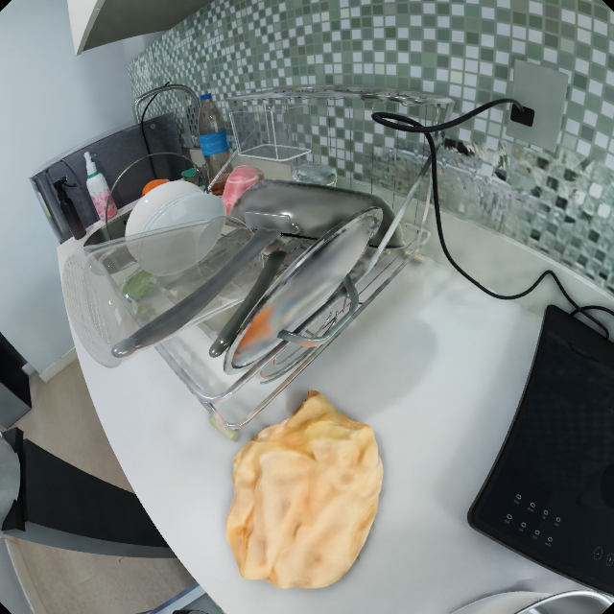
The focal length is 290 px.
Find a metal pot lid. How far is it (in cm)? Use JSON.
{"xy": [351, 234], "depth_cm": 19.8}
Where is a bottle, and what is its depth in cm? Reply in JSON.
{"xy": [208, 120], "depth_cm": 61.3}
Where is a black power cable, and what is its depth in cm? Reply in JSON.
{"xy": [411, 129], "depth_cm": 20.2}
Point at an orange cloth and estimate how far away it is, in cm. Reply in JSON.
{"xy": [285, 514], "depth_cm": 21.6}
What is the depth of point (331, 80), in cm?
43.0
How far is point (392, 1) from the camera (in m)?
0.256
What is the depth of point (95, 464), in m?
1.023
